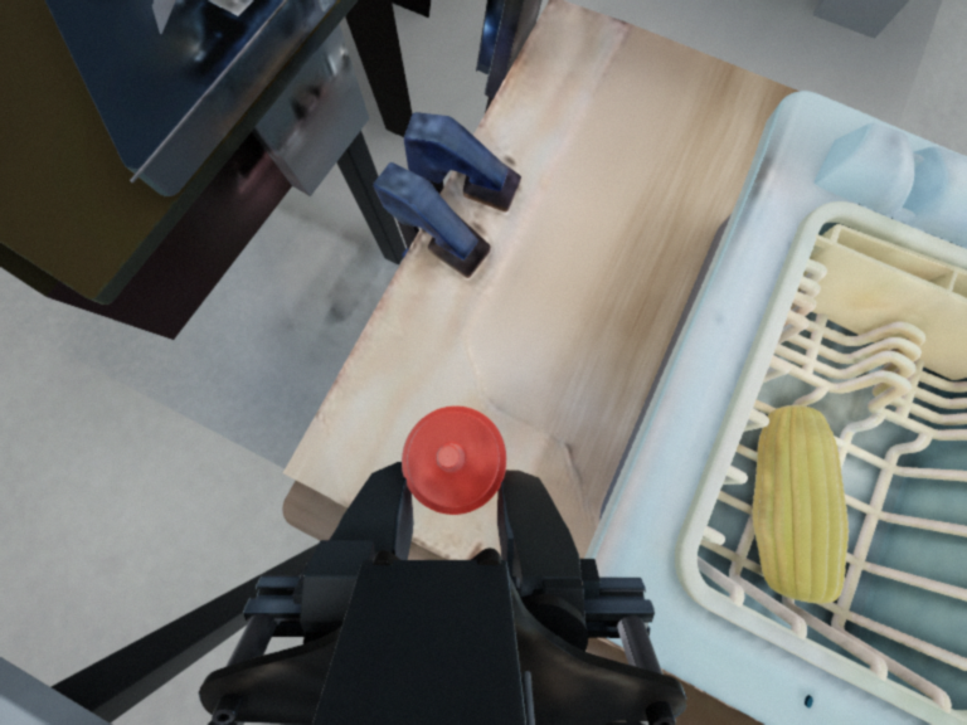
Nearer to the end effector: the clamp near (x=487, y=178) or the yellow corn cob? yellow corn cob
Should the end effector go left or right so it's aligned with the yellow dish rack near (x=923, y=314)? right
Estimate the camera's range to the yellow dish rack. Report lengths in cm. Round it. 20
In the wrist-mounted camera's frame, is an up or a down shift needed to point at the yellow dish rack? up
